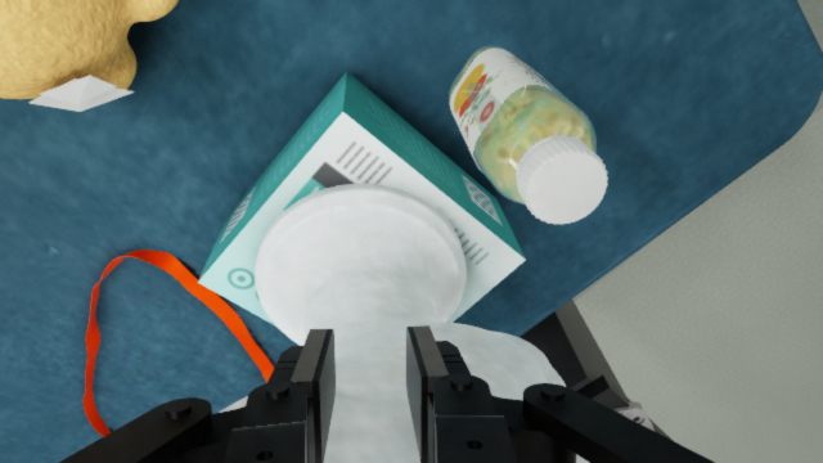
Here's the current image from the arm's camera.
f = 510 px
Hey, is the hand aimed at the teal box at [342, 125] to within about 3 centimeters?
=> No.
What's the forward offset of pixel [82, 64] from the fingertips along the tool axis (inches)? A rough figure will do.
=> Around 7 inches.
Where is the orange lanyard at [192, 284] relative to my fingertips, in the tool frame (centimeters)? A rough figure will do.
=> Left by 16 centimeters, then down by 6 centimeters, then forward by 32 centimeters.
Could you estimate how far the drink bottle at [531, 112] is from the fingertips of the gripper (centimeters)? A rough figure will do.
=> Around 17 centimeters.
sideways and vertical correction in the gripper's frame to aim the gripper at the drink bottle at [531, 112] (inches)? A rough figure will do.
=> Right by 3 inches, then up by 3 inches.
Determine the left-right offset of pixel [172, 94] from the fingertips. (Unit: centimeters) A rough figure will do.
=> Left by 14 centimeters.
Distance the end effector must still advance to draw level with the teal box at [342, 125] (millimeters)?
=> Around 170 millimeters.
